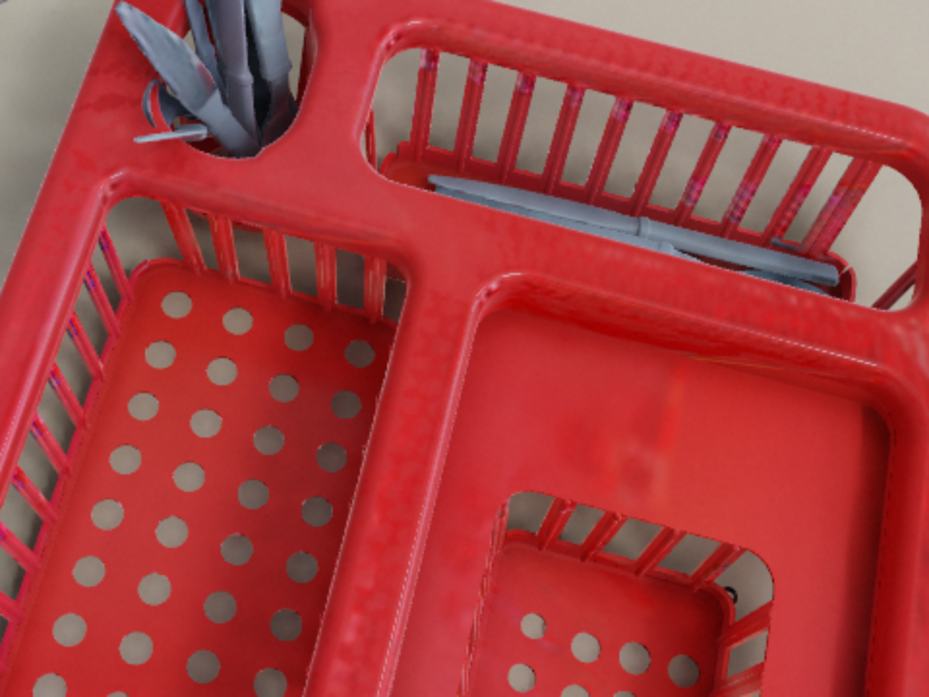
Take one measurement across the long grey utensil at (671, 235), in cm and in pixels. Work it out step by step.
Physical size ≈ 14.2 cm
Edge pixels: (433, 174), (837, 278)
Size in the image = √((837 - 433)² + (278 - 174)²) = 417 px
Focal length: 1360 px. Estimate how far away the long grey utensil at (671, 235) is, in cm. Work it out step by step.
Depth = focal length × physical size / size in the image = 1360 × 14.2 / 417 = 46.3 cm
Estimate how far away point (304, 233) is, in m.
0.396
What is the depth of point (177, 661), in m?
0.406
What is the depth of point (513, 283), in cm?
39.0
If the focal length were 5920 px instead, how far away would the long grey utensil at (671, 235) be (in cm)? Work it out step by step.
Depth = focal length × physical size / size in the image = 5920 × 14.2 / 417 = 201.6 cm
